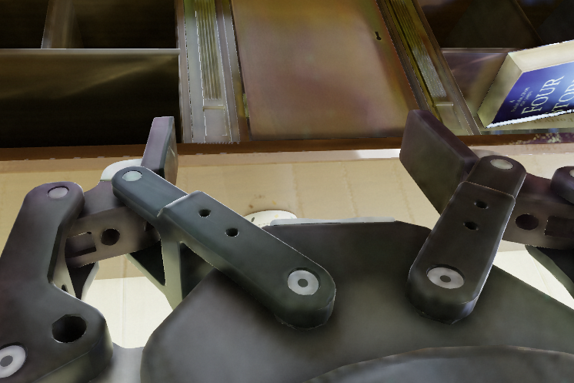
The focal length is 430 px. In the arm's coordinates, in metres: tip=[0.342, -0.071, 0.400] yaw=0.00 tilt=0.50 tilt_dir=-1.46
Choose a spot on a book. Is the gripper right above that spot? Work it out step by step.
Book: at (530, 78)
Going straight down, the gripper lands: above the image
Offset right in the image ~ 0.284 m
Offset up in the image ~ -0.173 m
Image right, in the arm's axes = (cos(yaw), sin(yaw)) = (cos(0.00), sin(0.00)) = (1.000, 0.000)
Image up, in the arm's axes = (-sin(yaw), cos(yaw)) = (0.000, 1.000)
Move = offset right * image right + offset up * image up = 0.284 * (1.000, 0.000) + (-0.173) * (0.000, 1.000) = (0.284, -0.173) m
Goal = tip + move = (0.342, -0.071) + (0.284, -0.173) = (0.626, -0.244) m
Length of the move = sqrt(0.284**2 + (-0.173)**2) = 0.333 m
Lined up (within 0.02 m)? 0.333 >= 0.02, so no
